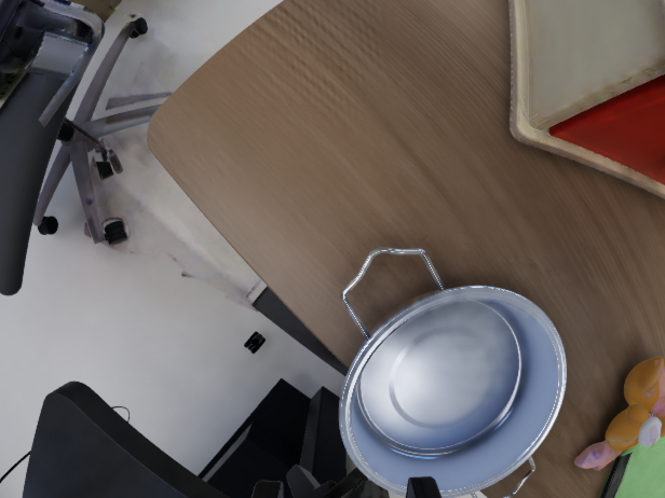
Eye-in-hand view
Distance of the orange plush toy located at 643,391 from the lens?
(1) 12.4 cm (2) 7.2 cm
(1) 12.4 cm
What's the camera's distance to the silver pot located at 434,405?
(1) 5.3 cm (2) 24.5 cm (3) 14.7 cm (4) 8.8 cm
(3) 14.7 cm
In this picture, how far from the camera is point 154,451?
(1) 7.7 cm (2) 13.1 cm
(2) 13.1 cm
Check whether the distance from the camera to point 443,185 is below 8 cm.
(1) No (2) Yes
(1) No
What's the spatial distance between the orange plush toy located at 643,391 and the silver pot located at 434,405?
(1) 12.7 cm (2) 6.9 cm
(1) 12.7 cm
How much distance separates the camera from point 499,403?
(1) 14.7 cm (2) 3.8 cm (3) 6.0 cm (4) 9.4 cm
(1) 14.7 cm
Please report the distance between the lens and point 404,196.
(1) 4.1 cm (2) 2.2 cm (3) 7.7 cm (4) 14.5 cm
(4) 14.5 cm
